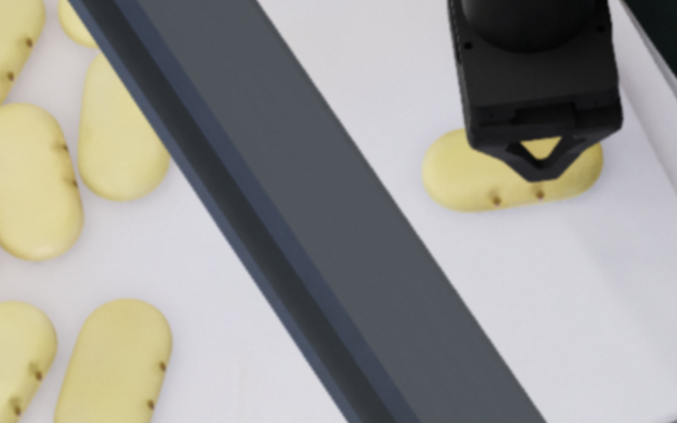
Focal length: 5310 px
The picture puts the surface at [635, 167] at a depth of 7.8 feet.
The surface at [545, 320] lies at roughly 7.7 feet from the camera.
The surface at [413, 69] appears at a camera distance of 7.9 feet.
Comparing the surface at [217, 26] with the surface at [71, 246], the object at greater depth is the surface at [71, 246].
